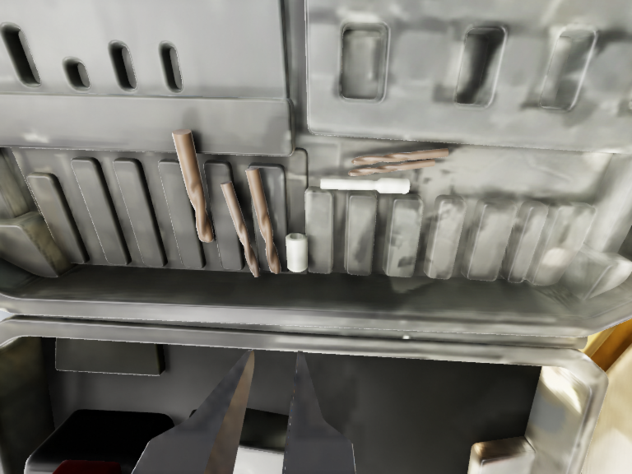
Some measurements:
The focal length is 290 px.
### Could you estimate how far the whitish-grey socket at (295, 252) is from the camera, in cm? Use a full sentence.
From where the picture was taken, the whitish-grey socket at (295, 252) is about 12.8 cm away.

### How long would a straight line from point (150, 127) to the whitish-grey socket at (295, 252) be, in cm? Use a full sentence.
A string stretched from point (150, 127) to the whitish-grey socket at (295, 252) would measure 7.5 cm.

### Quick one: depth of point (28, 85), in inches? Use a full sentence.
Looking through the camera, point (28, 85) is about 4.2 in away.

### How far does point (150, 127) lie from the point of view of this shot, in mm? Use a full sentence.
Point (150, 127) appears at a camera distance of 108 mm.

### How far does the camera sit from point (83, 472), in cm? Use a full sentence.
The range from the camera to point (83, 472) is 13.8 cm.

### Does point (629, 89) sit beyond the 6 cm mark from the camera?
yes

